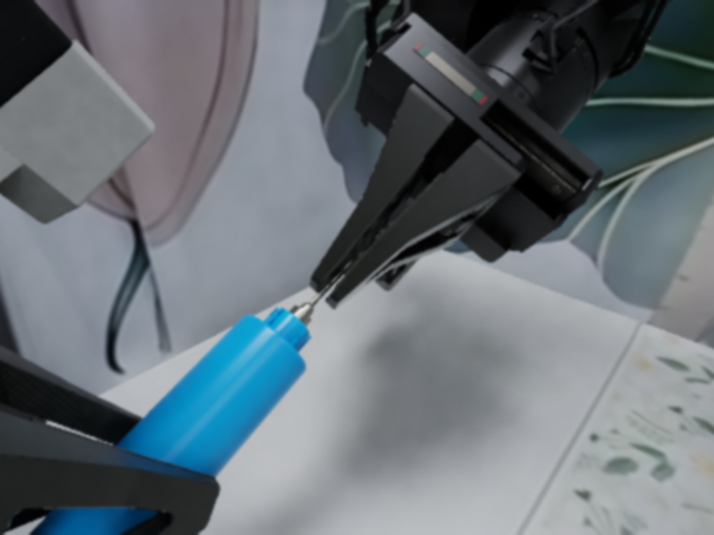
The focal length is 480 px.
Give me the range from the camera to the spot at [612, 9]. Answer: roughly 207 millimetres
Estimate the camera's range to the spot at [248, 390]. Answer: roughly 151 millimetres
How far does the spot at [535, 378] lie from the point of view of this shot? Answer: roughly 323 millimetres
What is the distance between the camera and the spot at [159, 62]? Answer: roughly 259 millimetres
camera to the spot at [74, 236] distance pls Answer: roughly 282 millimetres
